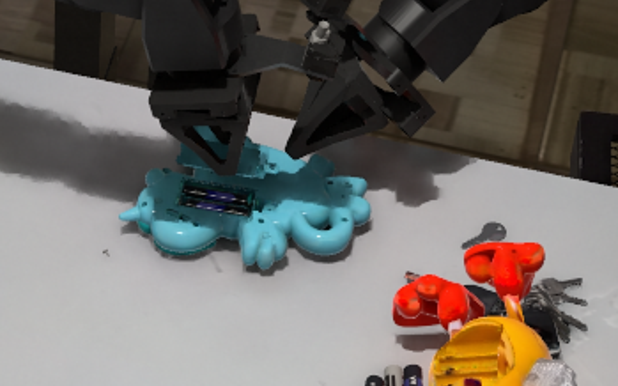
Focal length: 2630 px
In the real scene, the surface at (220,326) and the yellow toy duck @ (514,372) are separated by 0.24 m, point to point.
The distance between the lens and the turquoise toy animal @ (190,229) is 2.00 m.
In this image, the depth of the yellow toy duck @ (514,372) is roughly 1.85 m.
The range from the camera to the surface at (174,131) is 1.94 m.
From the lens, the surface at (151,172) is about 2.04 m away.
Measured from the camera, the surface at (220,326) is 1.96 m away.
Measured point to point, the turquoise toy animal @ (190,229) and the surface at (174,131) are 0.09 m apart.
